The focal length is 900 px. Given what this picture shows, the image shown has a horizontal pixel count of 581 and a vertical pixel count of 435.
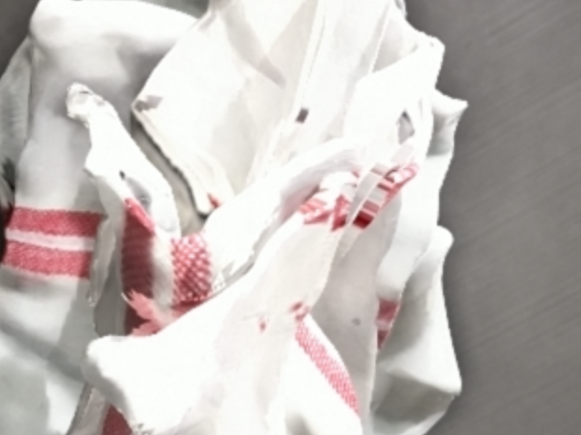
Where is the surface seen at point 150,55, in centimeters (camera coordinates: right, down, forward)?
(-4.3, -5.0, 27.8)

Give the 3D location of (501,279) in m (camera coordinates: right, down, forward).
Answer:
(0.078, 0.024, 0.349)

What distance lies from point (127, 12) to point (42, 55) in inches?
1.16

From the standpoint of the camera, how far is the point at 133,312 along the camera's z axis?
0.238m

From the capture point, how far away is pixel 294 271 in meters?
0.237

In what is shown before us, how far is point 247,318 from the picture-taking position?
0.730 ft

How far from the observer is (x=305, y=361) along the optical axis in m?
0.278

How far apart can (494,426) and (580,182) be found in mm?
105

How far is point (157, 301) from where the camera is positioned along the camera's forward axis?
22.2cm

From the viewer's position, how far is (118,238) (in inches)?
8.66

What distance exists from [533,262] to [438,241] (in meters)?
0.050

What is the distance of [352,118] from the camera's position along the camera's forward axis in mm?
267

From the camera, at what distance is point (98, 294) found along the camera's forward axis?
29.5 cm
